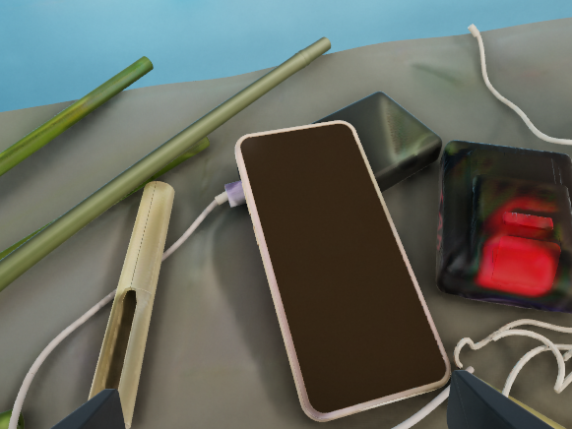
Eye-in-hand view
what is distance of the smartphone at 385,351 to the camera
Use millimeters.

Approximately 253 mm.

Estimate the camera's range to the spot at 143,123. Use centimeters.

Depth: 37.9 cm.

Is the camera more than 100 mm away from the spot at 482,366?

yes

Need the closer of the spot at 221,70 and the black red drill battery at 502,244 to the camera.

The black red drill battery at 502,244, it seems.

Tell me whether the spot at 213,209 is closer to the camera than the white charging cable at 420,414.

no

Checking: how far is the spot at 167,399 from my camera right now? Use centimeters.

Close to 26.0 cm.

